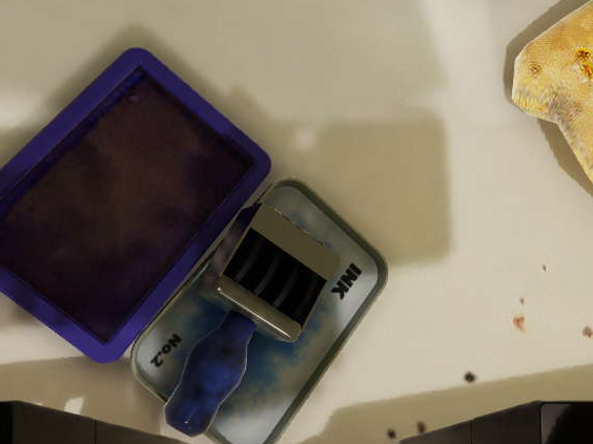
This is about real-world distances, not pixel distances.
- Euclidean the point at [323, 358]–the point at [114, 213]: 4.1 inches
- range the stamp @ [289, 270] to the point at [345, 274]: 1.7 inches
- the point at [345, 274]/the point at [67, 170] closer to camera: the point at [67, 170]
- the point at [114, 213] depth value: 9.2 inches
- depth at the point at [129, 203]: 9.3 inches
